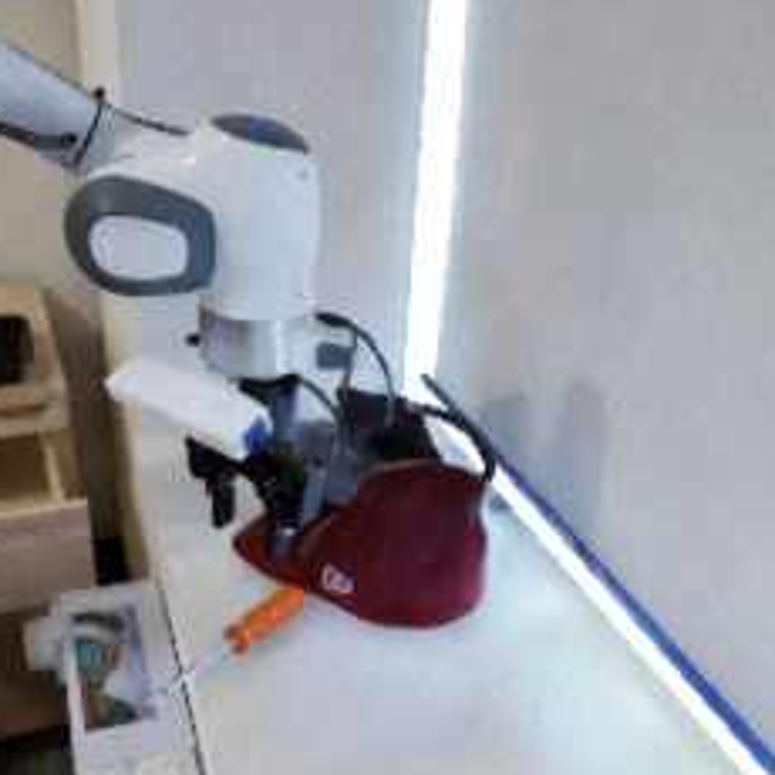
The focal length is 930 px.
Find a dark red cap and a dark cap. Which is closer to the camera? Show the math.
Dark red cap: pixel (389, 523), depth ≈ 88.8 cm
Dark cap: pixel (412, 443), depth ≈ 102.6 cm
Comparison: 88.8 < 102.6
Answer: dark red cap
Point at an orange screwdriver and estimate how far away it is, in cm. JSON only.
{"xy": [247, 628], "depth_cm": 83.6}
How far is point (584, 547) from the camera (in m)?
0.934
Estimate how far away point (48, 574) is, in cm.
127.8
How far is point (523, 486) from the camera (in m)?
1.040
